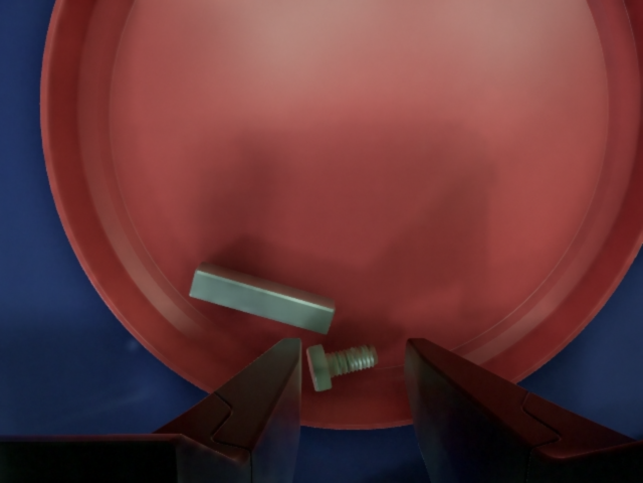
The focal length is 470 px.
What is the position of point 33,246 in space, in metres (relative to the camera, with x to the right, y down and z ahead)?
(-0.069, 0.001, 0.113)

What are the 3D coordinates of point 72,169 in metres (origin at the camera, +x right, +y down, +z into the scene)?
(-0.053, -0.015, 0.101)

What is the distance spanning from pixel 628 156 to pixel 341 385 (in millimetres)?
85

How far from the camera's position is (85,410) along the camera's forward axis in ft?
0.409

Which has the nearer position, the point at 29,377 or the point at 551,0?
the point at 551,0

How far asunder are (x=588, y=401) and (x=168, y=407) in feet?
0.368

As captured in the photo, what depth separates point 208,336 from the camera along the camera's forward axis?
11.5 cm

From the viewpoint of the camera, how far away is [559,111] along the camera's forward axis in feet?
0.345

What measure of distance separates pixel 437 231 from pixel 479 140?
0.89 inches

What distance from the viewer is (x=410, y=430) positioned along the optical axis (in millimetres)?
128

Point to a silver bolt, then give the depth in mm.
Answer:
(348, 358), 112 mm

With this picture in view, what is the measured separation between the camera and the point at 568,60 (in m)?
0.103

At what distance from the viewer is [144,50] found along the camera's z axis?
0.100 metres

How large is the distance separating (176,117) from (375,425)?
0.085 m

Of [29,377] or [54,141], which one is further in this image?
[29,377]

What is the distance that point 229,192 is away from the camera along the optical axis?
0.108 m

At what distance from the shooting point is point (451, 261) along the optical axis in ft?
0.372
